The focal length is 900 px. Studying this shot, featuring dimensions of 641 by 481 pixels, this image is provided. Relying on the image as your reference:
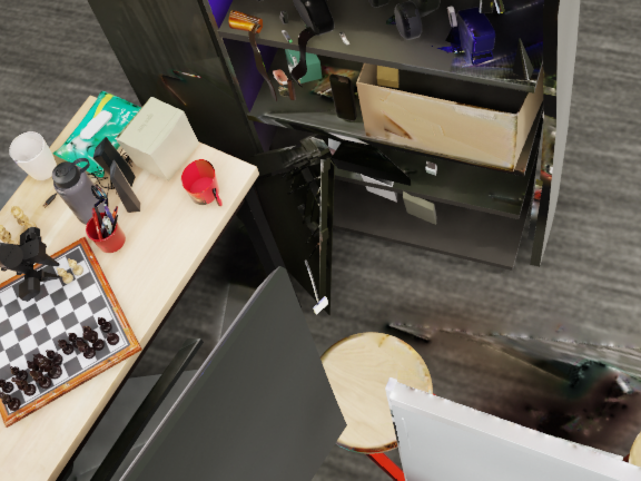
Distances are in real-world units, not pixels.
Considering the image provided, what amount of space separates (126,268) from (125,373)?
0.280 meters

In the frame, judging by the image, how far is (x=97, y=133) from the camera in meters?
2.516

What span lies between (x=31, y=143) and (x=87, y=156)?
6.28 inches

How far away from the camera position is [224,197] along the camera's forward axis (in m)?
2.397

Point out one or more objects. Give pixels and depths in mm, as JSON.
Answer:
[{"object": "red mug", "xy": [200, 180], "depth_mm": 2422}, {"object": "white cup", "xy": [33, 155], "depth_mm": 2515}, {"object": "red cup", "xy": [108, 246], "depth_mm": 2331}]

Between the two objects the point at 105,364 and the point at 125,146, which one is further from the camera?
the point at 125,146

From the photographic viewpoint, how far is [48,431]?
7.086 ft

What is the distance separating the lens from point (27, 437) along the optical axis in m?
2.161

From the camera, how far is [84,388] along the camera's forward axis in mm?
2199

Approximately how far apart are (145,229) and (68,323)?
319 mm

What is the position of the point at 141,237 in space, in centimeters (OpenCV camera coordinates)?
(-47.8, -0.7, 237.6)

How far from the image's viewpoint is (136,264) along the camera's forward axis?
2.341 m

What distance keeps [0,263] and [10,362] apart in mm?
304

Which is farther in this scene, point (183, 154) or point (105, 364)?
point (183, 154)

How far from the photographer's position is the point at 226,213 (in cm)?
237.8

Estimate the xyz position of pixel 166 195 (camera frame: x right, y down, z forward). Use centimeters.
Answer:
(-42.1, -12.3, 242.7)

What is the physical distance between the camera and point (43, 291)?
91.33 inches
